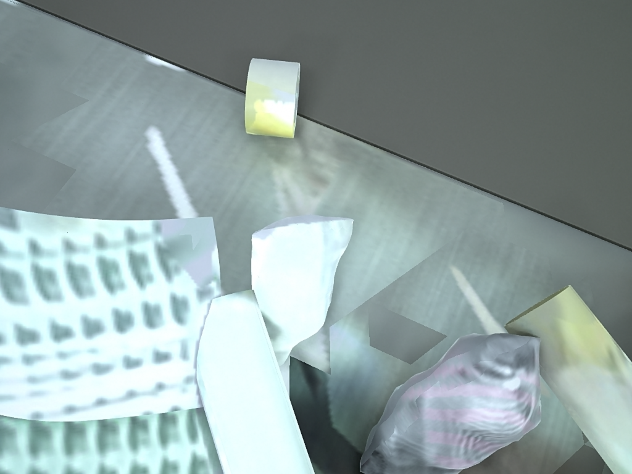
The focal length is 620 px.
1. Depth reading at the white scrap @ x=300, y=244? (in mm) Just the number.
463
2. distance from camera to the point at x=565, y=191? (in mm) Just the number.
612
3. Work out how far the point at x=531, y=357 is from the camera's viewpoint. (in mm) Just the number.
439
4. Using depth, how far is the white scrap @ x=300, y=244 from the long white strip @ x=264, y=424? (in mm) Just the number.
131
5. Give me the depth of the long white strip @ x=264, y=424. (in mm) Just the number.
423
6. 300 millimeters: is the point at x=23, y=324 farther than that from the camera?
yes
